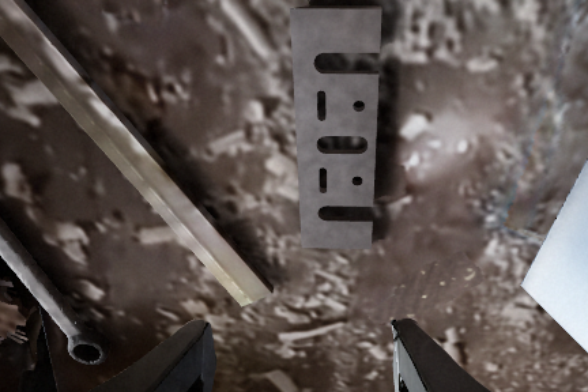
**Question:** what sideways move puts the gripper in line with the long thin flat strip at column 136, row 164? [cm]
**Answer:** That's 6 centimeters to the left.

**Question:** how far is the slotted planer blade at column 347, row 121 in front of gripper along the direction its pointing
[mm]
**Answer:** Estimated 51 millimeters.

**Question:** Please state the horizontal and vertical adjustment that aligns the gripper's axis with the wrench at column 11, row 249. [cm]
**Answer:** You'd move 11 centimeters to the left and 1 centimeter down.

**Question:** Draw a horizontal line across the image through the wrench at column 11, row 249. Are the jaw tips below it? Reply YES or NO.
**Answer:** YES.

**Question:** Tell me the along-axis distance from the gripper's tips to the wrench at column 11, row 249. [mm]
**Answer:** 60 millimeters or so.

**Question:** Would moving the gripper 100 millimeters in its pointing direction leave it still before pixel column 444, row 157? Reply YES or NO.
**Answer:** NO

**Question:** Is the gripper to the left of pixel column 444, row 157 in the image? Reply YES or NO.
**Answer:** YES

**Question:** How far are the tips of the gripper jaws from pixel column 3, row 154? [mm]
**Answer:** Around 120 millimeters to pixel column 3, row 154.

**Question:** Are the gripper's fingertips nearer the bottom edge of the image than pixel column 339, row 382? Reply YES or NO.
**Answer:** NO.

